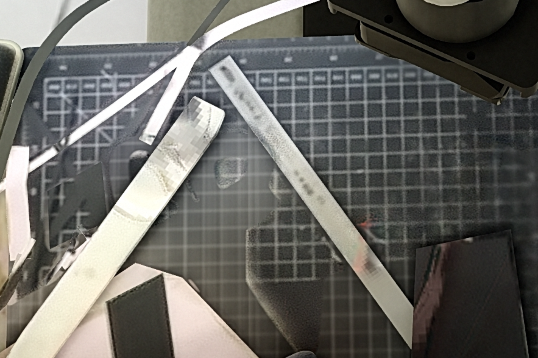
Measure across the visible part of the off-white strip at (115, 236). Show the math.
Physical size ≈ 2.3 cm
Edge pixels: (100, 225), (134, 249)
Size in pixels = √((134 − 100)² + (249 − 225)²) = 42 px
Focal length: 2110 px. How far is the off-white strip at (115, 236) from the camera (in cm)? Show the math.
Distance from the camera = focal length × physical size / size in pixels = 2110 × 2.3 / 42 = 115.5 cm
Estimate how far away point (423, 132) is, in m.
1.139
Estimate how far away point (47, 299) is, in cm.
112.9
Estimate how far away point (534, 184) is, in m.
1.125
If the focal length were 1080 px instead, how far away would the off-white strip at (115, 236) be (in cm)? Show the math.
Distance from the camera = focal length × physical size / size in pixels = 1080 × 2.3 / 42 = 59.1 cm
